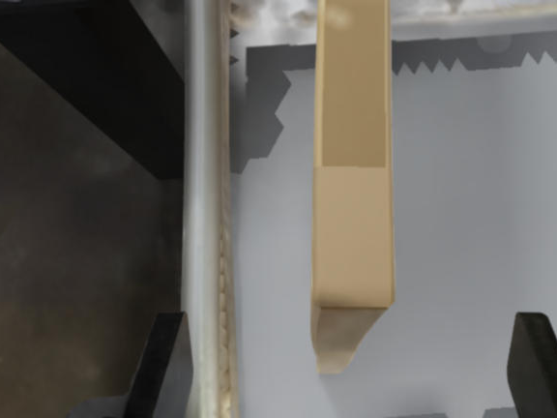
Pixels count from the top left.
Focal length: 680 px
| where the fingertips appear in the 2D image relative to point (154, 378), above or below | Above. |
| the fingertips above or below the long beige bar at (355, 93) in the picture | Below. |
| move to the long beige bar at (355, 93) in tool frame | Right 0.2 cm, then up 5.2 cm, then forward 2.7 cm. |
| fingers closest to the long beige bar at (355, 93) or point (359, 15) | The long beige bar. |
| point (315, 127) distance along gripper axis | 2.2 cm. |
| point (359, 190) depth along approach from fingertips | 0.9 cm. |
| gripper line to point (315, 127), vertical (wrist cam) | Up 4.4 cm. |
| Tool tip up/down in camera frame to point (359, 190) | Up. |
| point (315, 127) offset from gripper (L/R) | Left 0.9 cm. |
